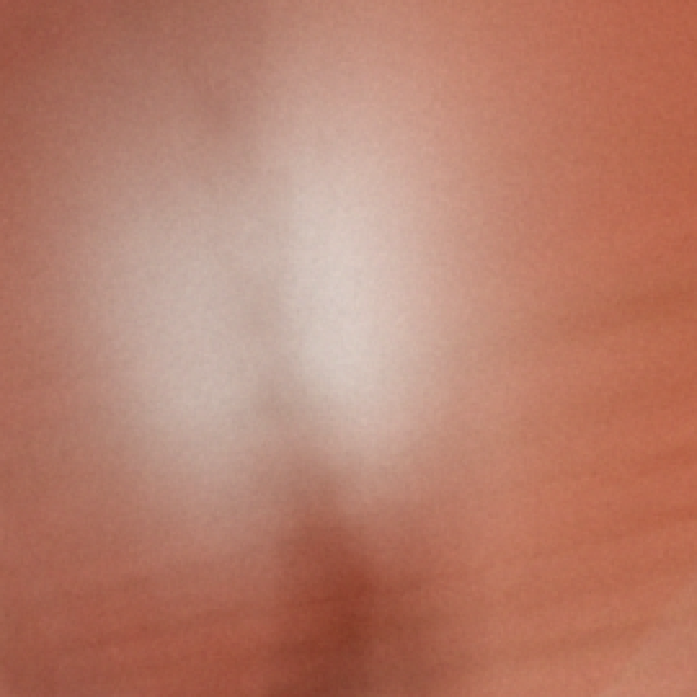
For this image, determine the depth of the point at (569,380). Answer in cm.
9.9 cm
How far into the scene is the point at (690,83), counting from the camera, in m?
0.093 m
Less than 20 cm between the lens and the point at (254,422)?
yes
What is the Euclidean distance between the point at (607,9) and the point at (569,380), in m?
0.046 m
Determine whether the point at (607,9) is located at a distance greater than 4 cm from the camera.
yes
